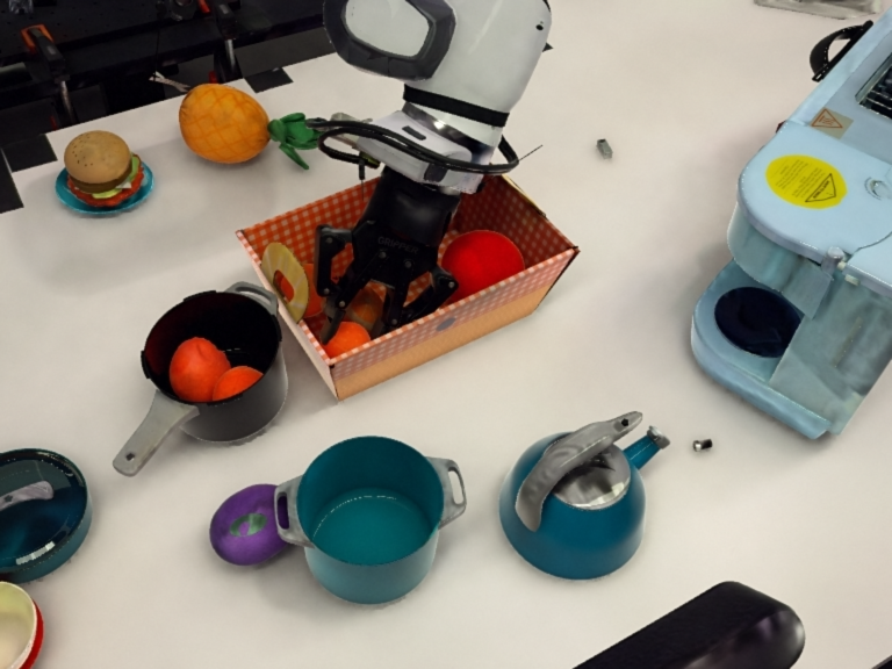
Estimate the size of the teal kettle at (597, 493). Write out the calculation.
True span ≈ 11.4 cm
Edge pixels: (511, 468), (645, 508)
Apparent span = √((645 - 511)² + (508 - 468)²) = 140 px
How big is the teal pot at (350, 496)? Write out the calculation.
True span ≈ 13.2 cm
Edge pixels: (310, 567), (439, 457)
Apparent span = √((439 - 310)² + (567 - 457)²) = 170 px
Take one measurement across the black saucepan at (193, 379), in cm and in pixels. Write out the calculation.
True span ≈ 12.2 cm
Edge pixels: (170, 309), (215, 442)
Apparent span = √((215 - 170)² + (442 - 309)²) = 140 px
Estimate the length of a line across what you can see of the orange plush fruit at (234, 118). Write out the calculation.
True span ≈ 8.0 cm
Edge pixels: (220, 162), (243, 91)
Apparent span = √((243 - 220)² + (162 - 91)²) = 75 px
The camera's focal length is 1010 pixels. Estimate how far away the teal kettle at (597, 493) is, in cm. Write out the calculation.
Distance = focal length × true span / apparent span = 1010 × 11.4 / 140 = 82.2 cm
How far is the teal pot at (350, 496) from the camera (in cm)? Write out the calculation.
Distance = focal length × true span / apparent span = 1010 × 13.2 / 170 = 78.4 cm
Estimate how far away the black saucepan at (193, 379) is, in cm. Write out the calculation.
Distance = focal length × true span / apparent span = 1010 × 12.2 / 140 = 88.0 cm
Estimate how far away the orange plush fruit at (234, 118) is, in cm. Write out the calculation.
Distance = focal length × true span / apparent span = 1010 × 8.0 / 75 = 107.7 cm
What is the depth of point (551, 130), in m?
1.194
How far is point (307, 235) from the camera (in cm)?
96.1
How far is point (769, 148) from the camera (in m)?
0.867
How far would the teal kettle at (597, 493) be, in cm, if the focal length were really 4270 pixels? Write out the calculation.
Distance = focal length × true span / apparent span = 4270 × 11.4 / 140 = 347.7 cm
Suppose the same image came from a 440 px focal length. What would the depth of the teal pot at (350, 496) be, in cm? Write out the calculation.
Distance = focal length × true span / apparent span = 440 × 13.2 / 170 = 34.2 cm
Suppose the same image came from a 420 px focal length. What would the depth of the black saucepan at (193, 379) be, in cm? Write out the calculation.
Distance = focal length × true span / apparent span = 420 × 12.2 / 140 = 36.6 cm
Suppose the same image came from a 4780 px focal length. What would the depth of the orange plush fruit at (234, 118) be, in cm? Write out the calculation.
Distance = focal length × true span / apparent span = 4780 × 8.0 / 75 = 509.9 cm
